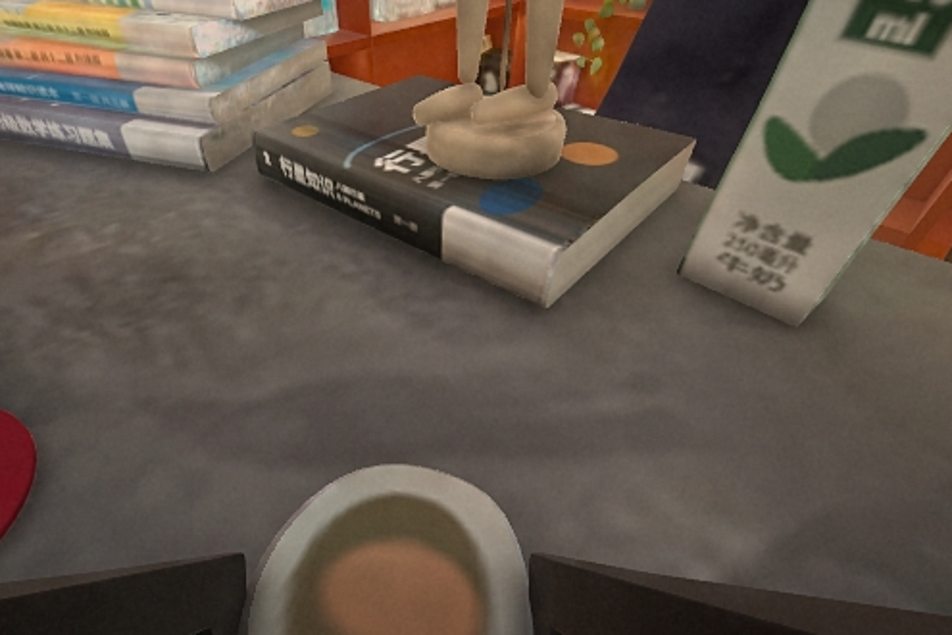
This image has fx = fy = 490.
(1) Question for the scene: gripper goes 0.1 m ahead in its facing direction — is the orange book at 129,66 still beyond it?
Solution: Yes
(2) Is the separation between the book at 289,101 and the tool tip below 0.2 m?
Solution: No
(3) How much do the fingers need to go left or right to get in line with the orange book at 129,66?
Solution: Left: 0.186 m
